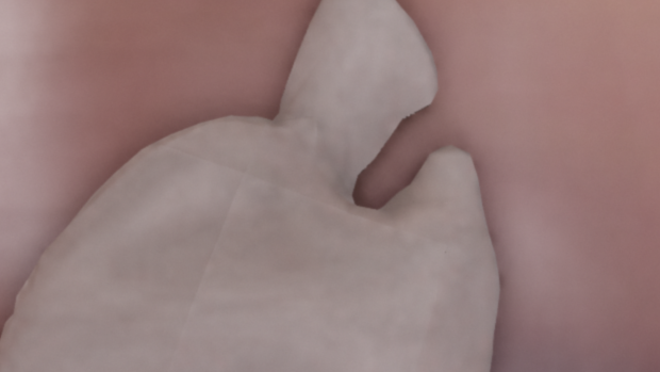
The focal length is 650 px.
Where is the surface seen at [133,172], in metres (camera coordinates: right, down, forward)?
(-0.038, -0.003, 0.121)

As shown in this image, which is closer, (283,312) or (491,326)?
(283,312)

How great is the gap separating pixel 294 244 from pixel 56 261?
4.7 cm

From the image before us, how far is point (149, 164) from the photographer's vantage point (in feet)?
0.397

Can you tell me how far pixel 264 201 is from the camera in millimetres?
122

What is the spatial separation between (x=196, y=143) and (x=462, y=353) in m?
0.067

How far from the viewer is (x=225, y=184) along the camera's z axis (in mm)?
120

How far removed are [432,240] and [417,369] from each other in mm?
24

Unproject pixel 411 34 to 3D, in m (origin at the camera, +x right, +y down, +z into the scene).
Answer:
(0.017, -0.033, 0.143)

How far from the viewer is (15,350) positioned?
0.396ft

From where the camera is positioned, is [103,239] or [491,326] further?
[491,326]

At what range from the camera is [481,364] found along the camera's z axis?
14.0 centimetres

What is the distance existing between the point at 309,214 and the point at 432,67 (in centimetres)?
5.0

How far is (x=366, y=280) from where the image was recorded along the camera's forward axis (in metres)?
0.116

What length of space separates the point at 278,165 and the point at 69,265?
4.4cm

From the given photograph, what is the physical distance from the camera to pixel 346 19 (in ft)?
0.458

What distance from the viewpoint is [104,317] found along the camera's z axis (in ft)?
0.379

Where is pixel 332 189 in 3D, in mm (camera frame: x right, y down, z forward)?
(1, 1, 132)

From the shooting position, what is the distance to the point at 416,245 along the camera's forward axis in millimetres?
121

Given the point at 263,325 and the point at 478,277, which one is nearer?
the point at 263,325
